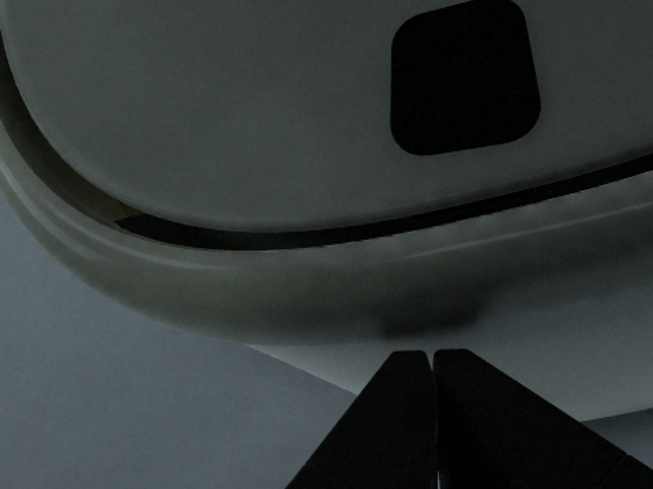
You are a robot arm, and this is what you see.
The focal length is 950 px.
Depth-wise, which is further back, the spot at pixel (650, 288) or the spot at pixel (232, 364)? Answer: spot at pixel (232, 364)
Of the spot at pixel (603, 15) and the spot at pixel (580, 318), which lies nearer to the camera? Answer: spot at pixel (603, 15)
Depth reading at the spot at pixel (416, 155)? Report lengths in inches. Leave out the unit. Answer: 4
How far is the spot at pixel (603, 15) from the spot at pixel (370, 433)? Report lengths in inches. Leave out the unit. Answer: 2
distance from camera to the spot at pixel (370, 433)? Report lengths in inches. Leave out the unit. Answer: 3
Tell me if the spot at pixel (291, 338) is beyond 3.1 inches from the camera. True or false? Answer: true
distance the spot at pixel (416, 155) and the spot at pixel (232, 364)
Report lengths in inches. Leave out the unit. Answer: 6
